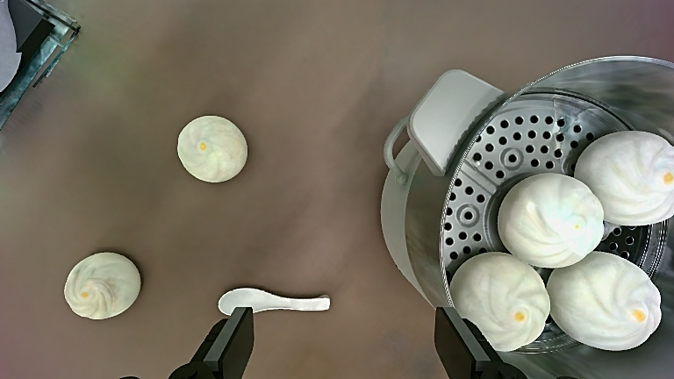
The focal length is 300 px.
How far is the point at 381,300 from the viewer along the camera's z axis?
411 millimetres

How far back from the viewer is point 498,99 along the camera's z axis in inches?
8.04

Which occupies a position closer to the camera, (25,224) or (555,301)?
(555,301)

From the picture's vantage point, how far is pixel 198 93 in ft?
1.275

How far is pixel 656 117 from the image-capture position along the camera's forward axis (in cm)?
24.6

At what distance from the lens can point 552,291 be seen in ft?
0.864

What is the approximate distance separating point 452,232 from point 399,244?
5.1 centimetres

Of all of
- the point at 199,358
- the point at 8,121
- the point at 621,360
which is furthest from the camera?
the point at 8,121

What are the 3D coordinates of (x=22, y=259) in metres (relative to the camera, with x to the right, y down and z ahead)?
(-0.404, 0.090, 0.391)

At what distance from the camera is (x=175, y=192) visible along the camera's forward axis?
0.394 meters

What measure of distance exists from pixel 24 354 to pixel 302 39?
1.795 feet

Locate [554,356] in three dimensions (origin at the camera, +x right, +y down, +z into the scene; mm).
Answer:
(194, 149, 272)

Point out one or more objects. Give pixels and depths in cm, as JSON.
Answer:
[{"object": "white spoon", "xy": [258, 303], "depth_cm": 40.2}, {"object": "silver steamer", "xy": [638, 85], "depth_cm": 22.6}, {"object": "grey pot", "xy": [397, 199], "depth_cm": 30.4}, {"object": "white bun", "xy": [601, 301], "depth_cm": 23.7}]

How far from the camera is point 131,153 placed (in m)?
0.389

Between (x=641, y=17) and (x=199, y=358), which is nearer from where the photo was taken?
(x=199, y=358)

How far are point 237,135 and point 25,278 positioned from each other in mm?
336

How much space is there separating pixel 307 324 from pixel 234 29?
0.396 meters

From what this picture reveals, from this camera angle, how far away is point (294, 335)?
40.9 centimetres
